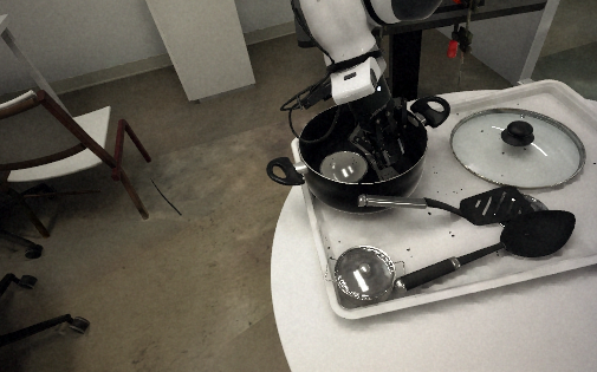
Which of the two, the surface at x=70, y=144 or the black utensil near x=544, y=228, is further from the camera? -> The surface at x=70, y=144
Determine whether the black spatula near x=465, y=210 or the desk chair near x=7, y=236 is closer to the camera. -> The black spatula
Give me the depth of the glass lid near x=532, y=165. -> 0.68 metres
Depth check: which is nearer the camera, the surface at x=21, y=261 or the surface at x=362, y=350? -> The surface at x=362, y=350
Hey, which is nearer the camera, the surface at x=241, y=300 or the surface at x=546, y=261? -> The surface at x=546, y=261
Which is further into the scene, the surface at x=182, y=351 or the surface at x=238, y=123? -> The surface at x=238, y=123
